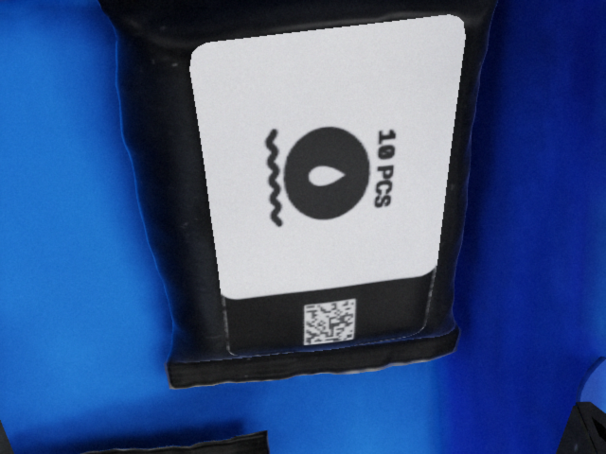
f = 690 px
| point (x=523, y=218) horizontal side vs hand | right |
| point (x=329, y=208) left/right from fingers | right by 1 cm |
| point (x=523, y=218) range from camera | 17 cm |
